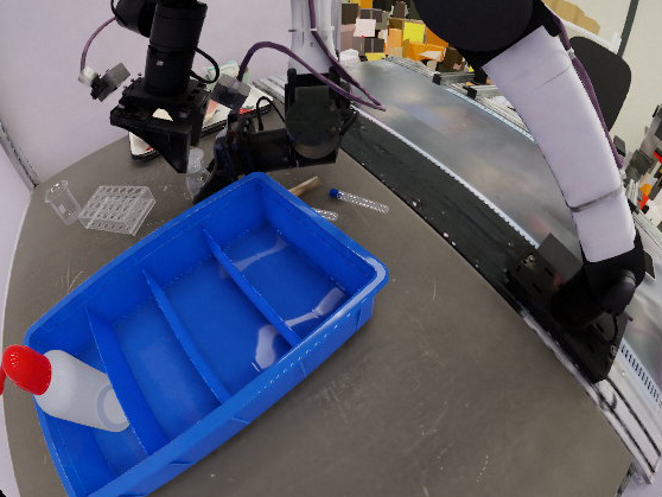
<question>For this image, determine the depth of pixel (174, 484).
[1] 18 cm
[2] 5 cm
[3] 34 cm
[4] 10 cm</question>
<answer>1</answer>
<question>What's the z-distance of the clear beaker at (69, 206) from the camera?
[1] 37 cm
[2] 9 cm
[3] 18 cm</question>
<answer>1</answer>
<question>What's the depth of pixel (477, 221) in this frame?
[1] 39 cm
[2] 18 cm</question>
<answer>1</answer>
